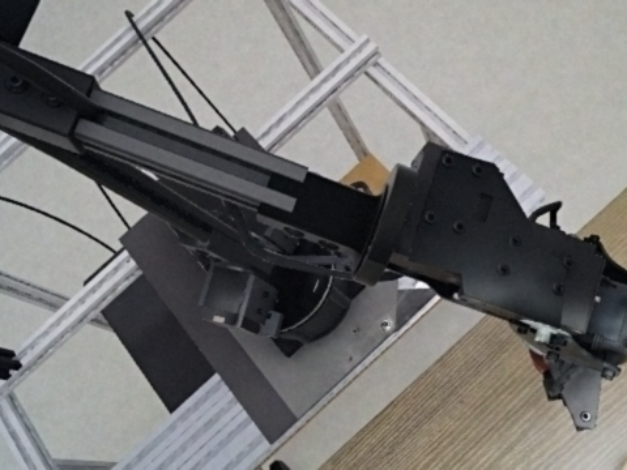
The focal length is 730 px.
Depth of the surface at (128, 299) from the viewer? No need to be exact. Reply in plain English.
The camera is 96 cm from the surface at (128, 299).
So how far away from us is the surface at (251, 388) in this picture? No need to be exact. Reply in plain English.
The surface at (251, 388) sits about 60 cm away.
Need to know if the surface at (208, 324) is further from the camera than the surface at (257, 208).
yep
